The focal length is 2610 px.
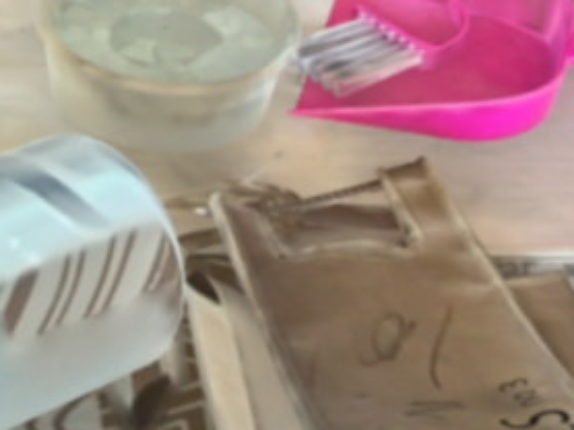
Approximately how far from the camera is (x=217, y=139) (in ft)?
3.69

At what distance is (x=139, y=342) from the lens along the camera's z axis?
94.4 cm

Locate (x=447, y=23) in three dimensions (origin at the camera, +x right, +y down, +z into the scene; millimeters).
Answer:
(75, -90, 1229)

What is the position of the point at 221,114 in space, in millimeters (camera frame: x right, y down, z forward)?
(-28, -43, 1114)

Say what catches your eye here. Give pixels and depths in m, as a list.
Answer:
- pink dustpan (480,106): 1.134 m
- brown bag (444,422): 0.914 m

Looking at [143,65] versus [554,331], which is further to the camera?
[143,65]

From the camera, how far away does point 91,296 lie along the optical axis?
3.019 feet

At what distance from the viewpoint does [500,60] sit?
1.21 meters

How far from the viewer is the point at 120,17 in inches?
45.52

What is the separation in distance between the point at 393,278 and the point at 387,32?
224 mm

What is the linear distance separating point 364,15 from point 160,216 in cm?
29.3

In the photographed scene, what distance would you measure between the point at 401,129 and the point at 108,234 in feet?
0.83

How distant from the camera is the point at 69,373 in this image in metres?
0.93

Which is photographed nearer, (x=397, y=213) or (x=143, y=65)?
(x=397, y=213)

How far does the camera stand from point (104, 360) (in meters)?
0.94

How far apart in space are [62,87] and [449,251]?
199 mm

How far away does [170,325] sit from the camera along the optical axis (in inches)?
37.48

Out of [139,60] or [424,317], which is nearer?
[424,317]
